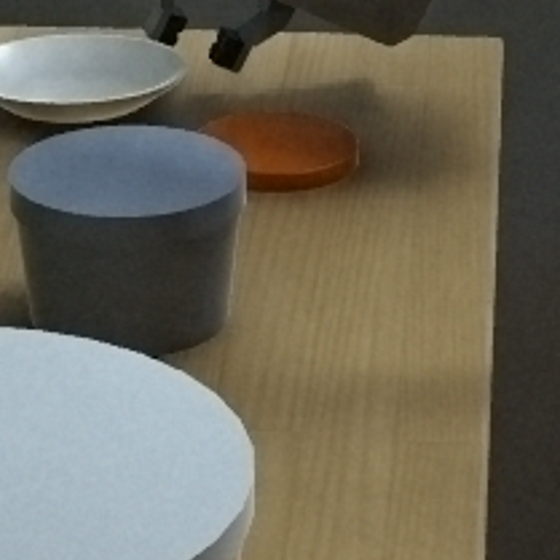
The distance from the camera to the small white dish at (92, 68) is 1.66 metres.
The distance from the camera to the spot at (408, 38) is 1.72 metres.
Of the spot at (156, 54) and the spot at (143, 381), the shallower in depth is the spot at (143, 381).
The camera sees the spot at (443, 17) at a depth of 1.94 metres.
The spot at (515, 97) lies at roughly 1.96 metres from the camera.
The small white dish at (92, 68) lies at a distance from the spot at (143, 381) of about 0.55 metres.
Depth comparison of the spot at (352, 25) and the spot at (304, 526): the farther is the spot at (352, 25).
